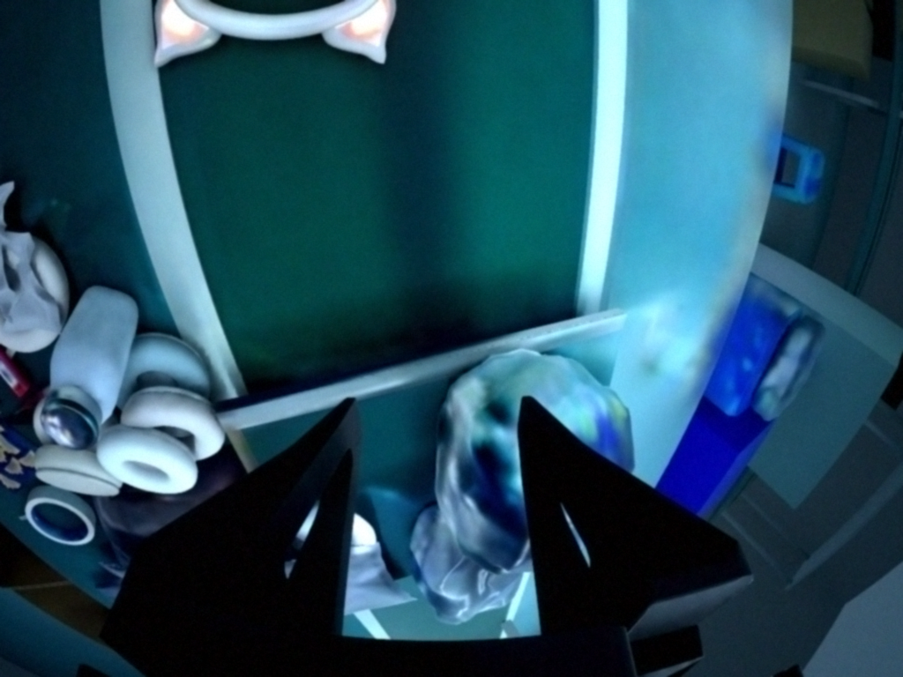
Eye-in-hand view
How far does the camera sit from the white cat ear headphones near (212, 19)? Roughly is fine.
6 in.

Right or left: which way to slide the gripper toward the white cat ear headphones near (212, 19)?
Left.

Is the white bottle near (89, 352) less than 14 in away from the gripper tips or not? True or false?
True.

With respect to the gripper, is the long thin bar near (314, 401) located on the left or on the right?
Left.

